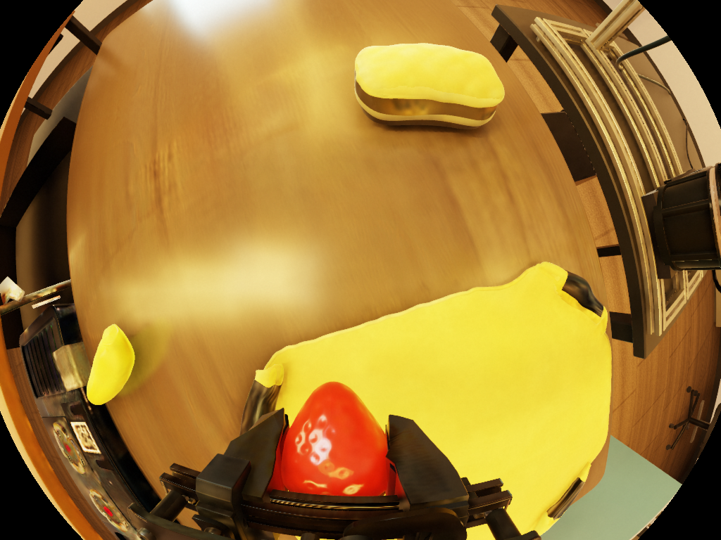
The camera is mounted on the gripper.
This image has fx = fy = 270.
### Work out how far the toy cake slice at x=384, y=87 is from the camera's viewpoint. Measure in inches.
4.6 in

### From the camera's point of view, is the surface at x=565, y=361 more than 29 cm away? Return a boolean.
False

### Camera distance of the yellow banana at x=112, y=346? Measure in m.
0.114 m

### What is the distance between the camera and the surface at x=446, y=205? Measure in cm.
15.0 cm

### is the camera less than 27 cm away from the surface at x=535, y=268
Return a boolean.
True

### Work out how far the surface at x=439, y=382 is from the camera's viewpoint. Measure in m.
0.144 m

